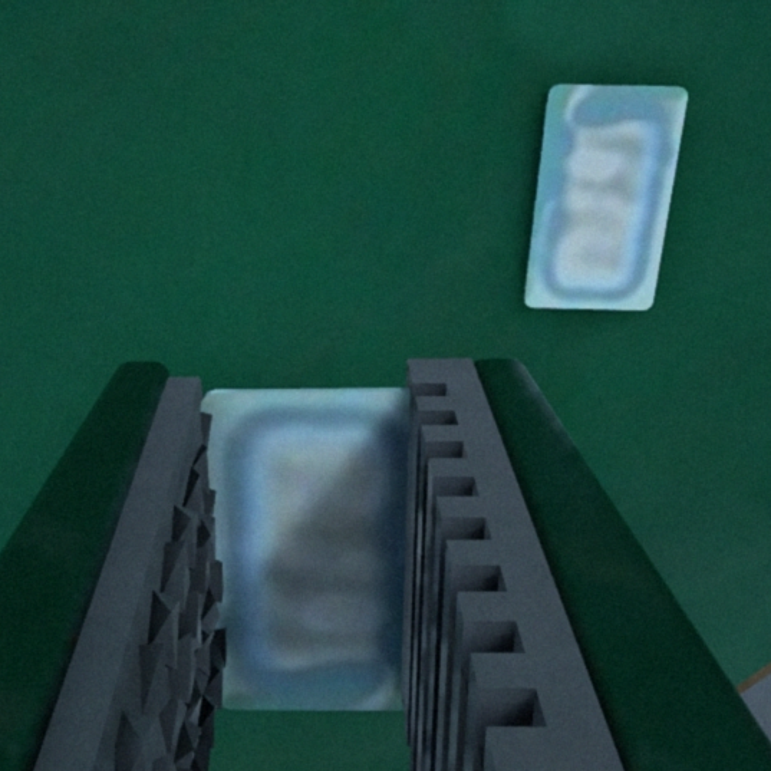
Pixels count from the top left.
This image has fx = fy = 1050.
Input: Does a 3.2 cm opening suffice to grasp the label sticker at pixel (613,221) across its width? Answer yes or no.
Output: Yes
